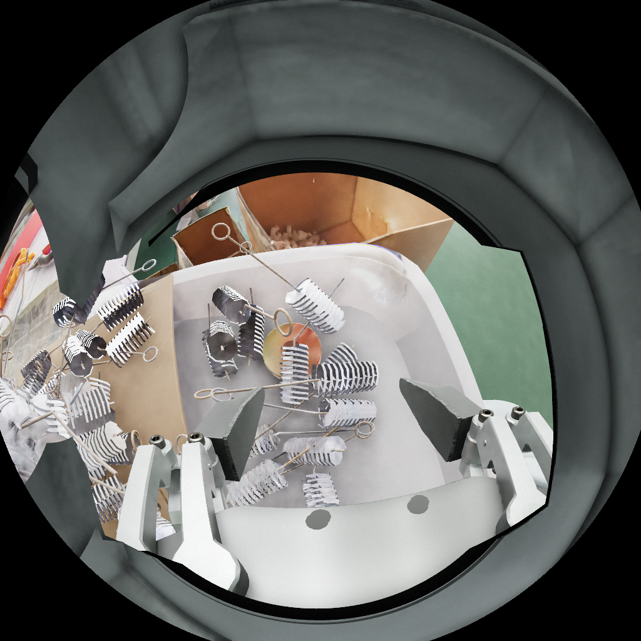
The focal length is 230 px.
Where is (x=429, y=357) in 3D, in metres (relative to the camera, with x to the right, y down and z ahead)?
(0.084, 0.029, 0.164)

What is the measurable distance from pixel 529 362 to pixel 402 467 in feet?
3.867

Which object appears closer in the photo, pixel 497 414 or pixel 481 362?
pixel 497 414

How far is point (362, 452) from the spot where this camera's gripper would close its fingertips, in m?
0.070

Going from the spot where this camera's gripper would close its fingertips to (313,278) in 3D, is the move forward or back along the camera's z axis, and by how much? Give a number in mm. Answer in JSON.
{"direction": "forward", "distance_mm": 62}

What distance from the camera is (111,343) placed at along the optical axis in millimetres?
117

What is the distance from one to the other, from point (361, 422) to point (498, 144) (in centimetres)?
15.5

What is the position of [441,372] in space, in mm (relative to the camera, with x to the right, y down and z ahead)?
(90, 39, 155)

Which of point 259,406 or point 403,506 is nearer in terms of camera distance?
point 403,506

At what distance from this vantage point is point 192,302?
0.609 ft

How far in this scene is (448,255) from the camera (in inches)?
41.87

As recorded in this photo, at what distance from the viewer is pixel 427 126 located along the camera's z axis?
0.51 inches

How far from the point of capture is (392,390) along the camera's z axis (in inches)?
6.81

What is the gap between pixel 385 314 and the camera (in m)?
0.194

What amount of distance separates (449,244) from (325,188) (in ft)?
2.398

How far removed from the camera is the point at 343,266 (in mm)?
187

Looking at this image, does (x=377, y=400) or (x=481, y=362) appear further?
(x=481, y=362)

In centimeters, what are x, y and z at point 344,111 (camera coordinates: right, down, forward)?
(0.2, -1.6, 1.3)

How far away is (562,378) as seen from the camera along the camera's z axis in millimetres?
9

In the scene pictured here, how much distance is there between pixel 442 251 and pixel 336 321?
1.162 metres

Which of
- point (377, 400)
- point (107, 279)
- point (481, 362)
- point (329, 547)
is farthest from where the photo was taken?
point (481, 362)

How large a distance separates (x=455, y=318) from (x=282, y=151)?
1.076 metres

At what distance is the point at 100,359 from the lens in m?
0.131

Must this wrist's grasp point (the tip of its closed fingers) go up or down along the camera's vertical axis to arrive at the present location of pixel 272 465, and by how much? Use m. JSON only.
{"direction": "down", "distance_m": 0.052}

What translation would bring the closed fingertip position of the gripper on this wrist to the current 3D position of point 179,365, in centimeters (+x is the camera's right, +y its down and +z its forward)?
(-13.2, 0.3, 5.0)

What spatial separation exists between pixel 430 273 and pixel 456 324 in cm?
27.4

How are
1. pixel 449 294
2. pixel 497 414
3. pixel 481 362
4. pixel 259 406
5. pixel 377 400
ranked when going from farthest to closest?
pixel 449 294 → pixel 481 362 → pixel 497 414 → pixel 377 400 → pixel 259 406
